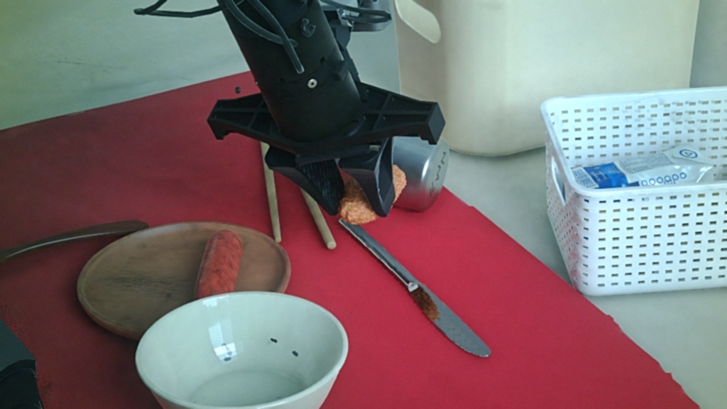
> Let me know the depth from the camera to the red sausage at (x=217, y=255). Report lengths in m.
Approximately 1.136 metres.
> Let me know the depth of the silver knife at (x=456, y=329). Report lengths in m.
Approximately 1.109 metres.
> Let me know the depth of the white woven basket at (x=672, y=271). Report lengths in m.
Approximately 1.143 metres.
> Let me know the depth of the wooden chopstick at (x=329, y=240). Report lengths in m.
Approximately 1.211 metres.
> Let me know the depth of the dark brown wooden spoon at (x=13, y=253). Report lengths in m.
Approximately 1.198 metres.
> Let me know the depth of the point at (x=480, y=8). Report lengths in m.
Approximately 1.264 metres.
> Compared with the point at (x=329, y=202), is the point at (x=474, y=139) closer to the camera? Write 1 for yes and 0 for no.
0
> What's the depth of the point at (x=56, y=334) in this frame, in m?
Approximately 1.129 metres.
